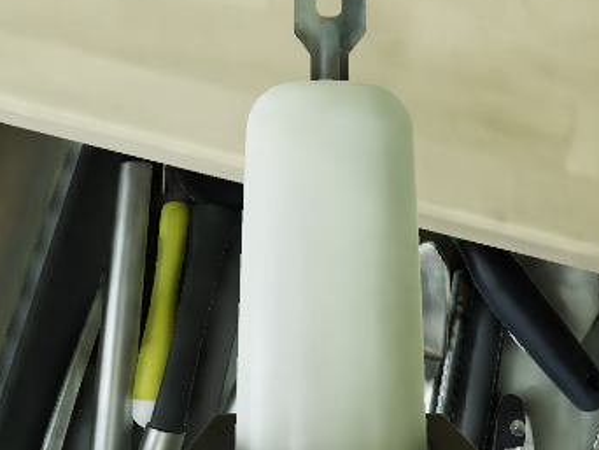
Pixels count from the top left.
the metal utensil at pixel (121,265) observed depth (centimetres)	34.9
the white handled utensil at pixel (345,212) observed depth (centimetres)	10.2
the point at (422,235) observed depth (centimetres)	38.2
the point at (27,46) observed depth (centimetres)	20.6
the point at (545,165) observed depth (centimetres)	20.3
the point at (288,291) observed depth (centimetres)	10.2
